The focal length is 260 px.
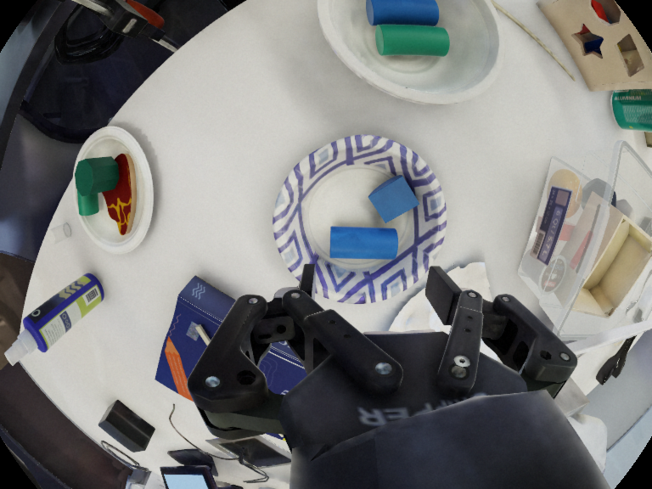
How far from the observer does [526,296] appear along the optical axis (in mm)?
280

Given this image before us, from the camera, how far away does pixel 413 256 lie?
0.23 meters

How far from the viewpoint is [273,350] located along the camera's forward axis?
0.25 metres

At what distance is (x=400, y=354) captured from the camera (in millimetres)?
81

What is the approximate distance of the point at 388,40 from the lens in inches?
6.29

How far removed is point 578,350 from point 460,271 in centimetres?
18.3

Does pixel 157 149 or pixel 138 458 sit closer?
pixel 157 149

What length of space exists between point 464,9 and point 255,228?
0.981ft

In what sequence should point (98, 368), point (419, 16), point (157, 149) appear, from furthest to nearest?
point (98, 368) → point (157, 149) → point (419, 16)

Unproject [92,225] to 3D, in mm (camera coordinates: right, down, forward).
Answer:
(-301, -25, 240)

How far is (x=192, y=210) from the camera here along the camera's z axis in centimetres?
24.6

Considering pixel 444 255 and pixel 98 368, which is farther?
pixel 98 368

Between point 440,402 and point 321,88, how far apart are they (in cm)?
24.0

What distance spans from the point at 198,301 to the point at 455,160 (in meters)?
0.29

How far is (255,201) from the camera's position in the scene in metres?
0.24

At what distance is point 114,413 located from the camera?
0.36m

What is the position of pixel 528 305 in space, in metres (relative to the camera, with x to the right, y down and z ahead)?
(0.287, 0.086, 0.285)

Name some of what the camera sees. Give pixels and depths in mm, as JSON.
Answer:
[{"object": "blue block", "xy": [385, 238], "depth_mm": 224}, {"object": "blue spray bottle", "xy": [87, 298], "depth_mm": 249}]
